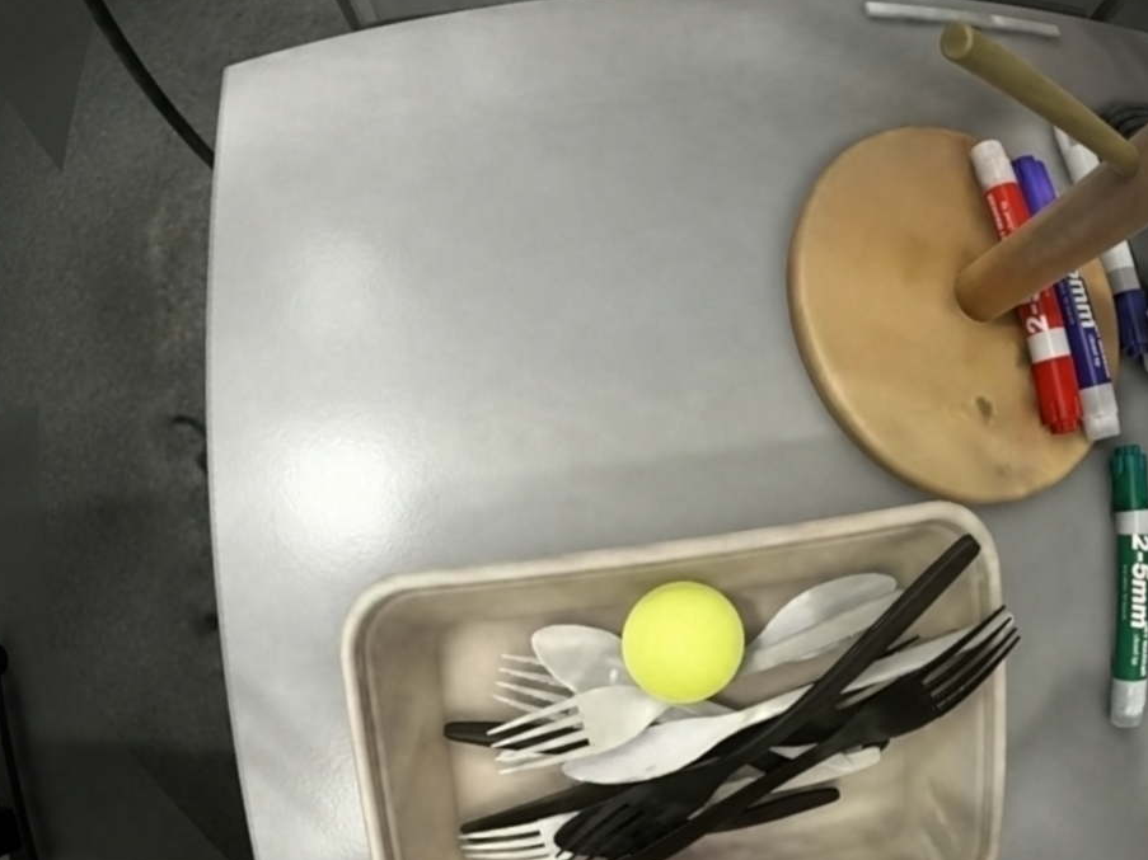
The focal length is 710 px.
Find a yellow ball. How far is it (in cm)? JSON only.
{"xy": [694, 630], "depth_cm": 20.2}
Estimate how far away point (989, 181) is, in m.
0.229
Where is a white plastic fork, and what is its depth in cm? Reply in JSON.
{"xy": [552, 827], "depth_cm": 23.3}
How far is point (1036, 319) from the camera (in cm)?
21.9
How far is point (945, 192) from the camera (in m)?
0.243
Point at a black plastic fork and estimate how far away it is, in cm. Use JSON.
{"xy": [674, 802], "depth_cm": 22.1}
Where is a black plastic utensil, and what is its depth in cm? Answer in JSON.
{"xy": [816, 795], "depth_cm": 22.8}
